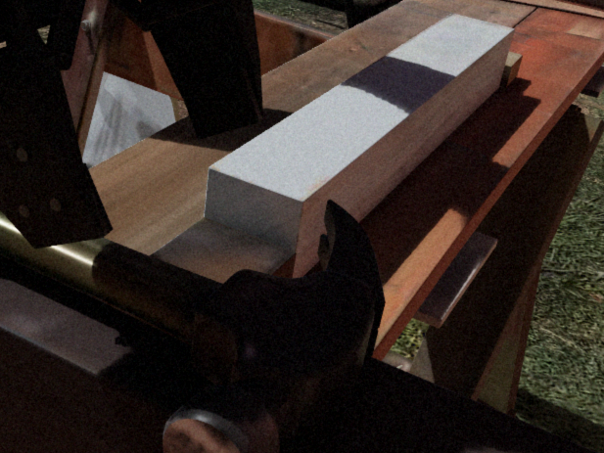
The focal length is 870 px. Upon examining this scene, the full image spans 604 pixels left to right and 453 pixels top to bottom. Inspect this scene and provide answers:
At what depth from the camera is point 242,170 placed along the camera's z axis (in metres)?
0.441

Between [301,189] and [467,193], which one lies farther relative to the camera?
[467,193]

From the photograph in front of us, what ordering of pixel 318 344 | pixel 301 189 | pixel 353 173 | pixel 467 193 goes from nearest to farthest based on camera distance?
pixel 318 344, pixel 301 189, pixel 353 173, pixel 467 193

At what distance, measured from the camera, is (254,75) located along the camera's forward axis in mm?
314

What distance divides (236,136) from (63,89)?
0.387 meters

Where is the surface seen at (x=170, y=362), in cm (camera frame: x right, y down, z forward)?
(-4.2, 4.4, 27.6)

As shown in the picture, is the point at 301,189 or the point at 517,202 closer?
the point at 301,189

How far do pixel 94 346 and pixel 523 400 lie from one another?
1.303 m

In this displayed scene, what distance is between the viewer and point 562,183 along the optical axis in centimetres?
81.1

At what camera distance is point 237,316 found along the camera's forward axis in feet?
0.851

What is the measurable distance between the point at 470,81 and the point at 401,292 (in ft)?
0.819

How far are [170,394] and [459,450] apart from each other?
0.290 ft

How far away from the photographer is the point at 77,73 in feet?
3.412

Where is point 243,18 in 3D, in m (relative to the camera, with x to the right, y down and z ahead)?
(-0.021, -0.074, 0.309)

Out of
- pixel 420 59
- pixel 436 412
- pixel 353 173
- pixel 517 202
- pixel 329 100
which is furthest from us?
pixel 517 202

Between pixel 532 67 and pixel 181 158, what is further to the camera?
pixel 532 67

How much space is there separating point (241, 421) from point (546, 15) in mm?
887

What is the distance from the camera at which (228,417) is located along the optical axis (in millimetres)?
217

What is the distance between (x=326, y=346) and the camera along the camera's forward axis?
0.253m

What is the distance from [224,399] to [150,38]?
2.837 ft

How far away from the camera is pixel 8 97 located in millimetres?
212

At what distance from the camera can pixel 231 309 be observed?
0.262 meters

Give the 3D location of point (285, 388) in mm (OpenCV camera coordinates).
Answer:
(-5, 45, 241)
